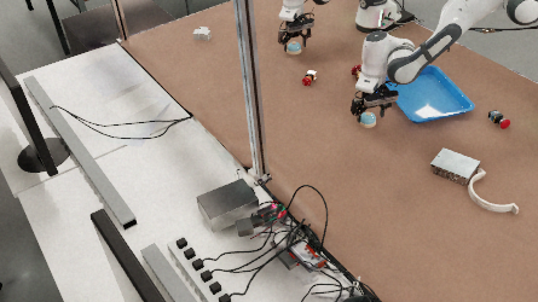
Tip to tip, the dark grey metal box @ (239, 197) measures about 0.19 m.
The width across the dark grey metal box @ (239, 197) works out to 0.12 m.
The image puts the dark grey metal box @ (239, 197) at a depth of 1.72 m.
